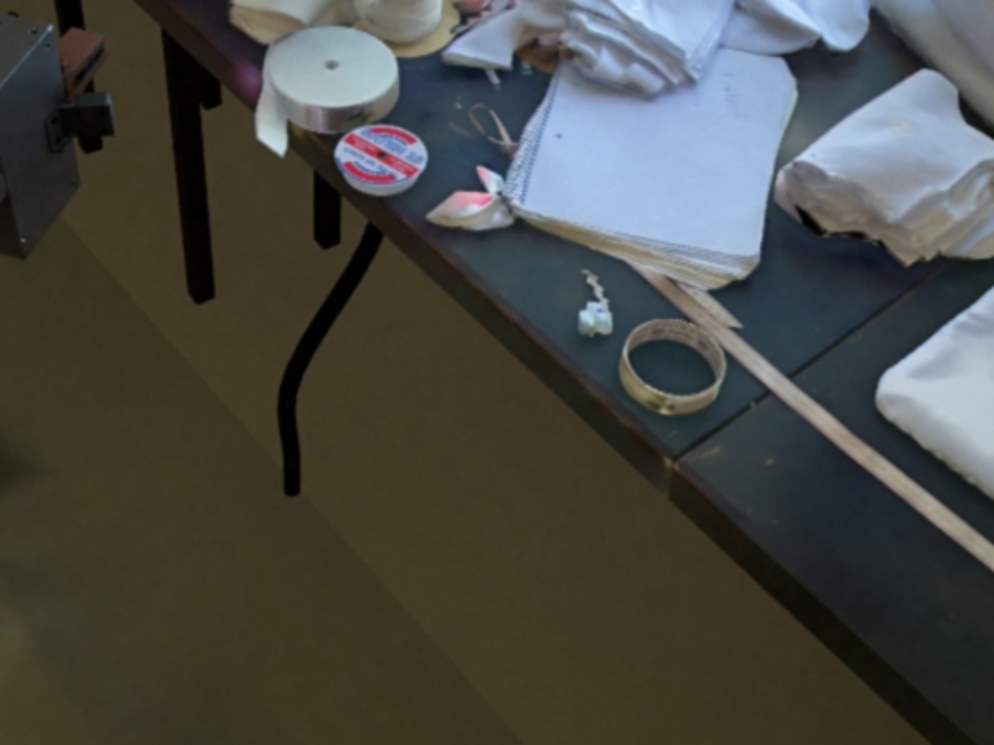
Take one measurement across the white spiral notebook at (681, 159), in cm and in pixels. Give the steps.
True size ≈ 22.6 cm
Opposite edges: (526, 124), (771, 180)
Size in the image = sqrt((771 - 526)^2 + (180 - 124)^2) = 251 px
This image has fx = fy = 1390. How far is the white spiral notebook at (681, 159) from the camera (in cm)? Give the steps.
Distance from the camera = focal length * true size / size in the image = 1390 * 22.6 / 251 = 125.2 cm
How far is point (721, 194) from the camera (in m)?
1.230
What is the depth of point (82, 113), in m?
0.956
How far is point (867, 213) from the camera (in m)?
1.202
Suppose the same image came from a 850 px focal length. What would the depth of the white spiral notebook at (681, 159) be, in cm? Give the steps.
Distance from the camera = focal length * true size / size in the image = 850 * 22.6 / 251 = 76.5 cm
